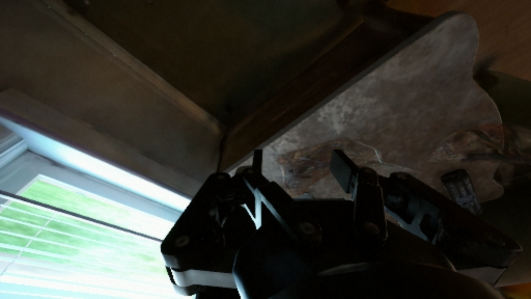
[request] Say whether pixel (396, 110) is less than 10 cm from the pincer tips.
[reply] no
[request] Could you say whether pixel (324, 115) or pixel (449, 22) is closer to the end effector tips?
[reply] pixel (324, 115)
